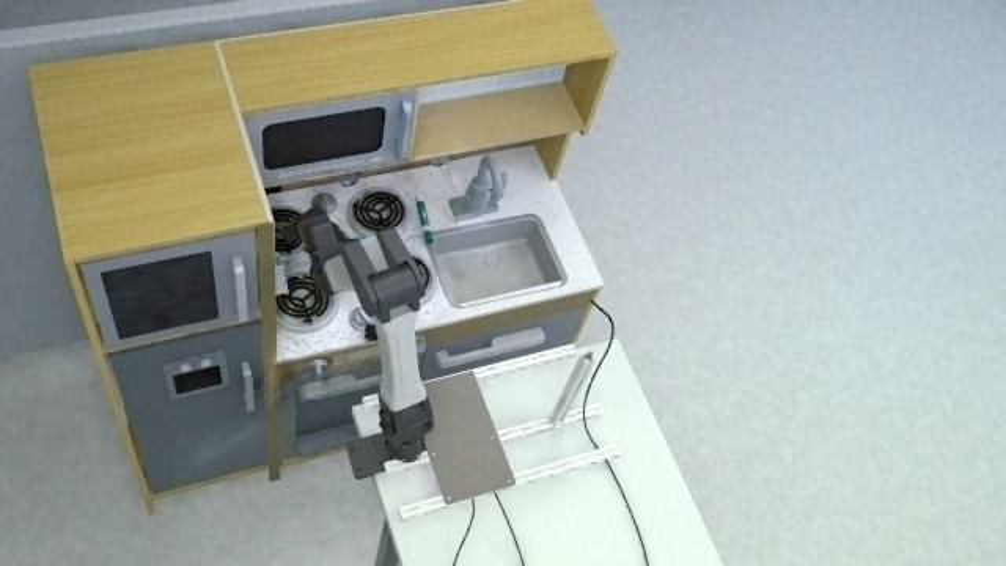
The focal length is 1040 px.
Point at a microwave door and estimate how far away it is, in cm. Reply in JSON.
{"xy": [312, 151], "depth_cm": 183.9}
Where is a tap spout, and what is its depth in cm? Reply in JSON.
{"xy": [489, 162], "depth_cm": 203.9}
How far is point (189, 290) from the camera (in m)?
1.64
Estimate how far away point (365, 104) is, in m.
1.77
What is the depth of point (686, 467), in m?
2.65
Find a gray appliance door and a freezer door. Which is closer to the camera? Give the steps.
Gray appliance door: pixel (190, 415), depth ≈ 201.3 cm
Freezer door: pixel (167, 282), depth ≈ 160.4 cm
Depths: 160.4 < 201.3
Closer: freezer door
